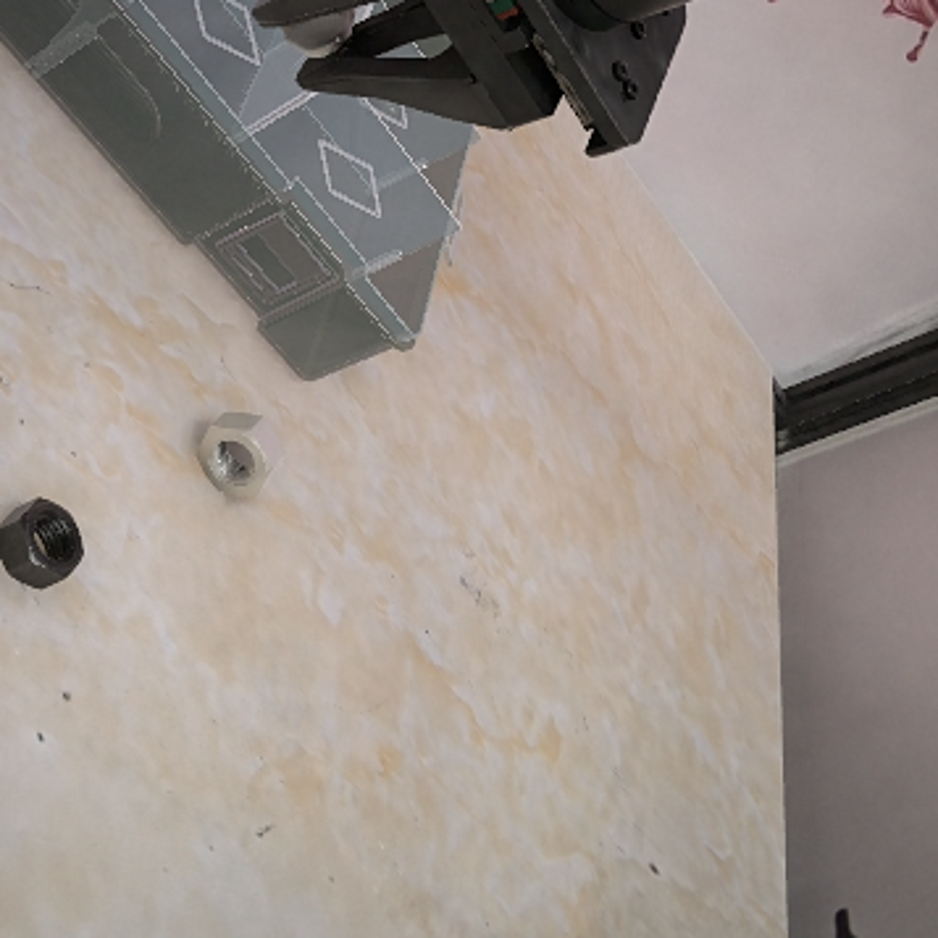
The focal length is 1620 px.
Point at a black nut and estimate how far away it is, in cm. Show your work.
Pixel: (40, 576)
Edges: (21, 507), (58, 582)
Apparent size = √((58 - 21)² + (582 - 507)²) = 84 px
Actual size ≈ 2.3 cm
Distance from the camera = focal length · actual size / apparent size = 1620 · 2.3 / 84 = 44.4 cm
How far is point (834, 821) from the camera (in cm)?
88.0
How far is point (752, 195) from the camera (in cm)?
103.4
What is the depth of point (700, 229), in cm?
105.7
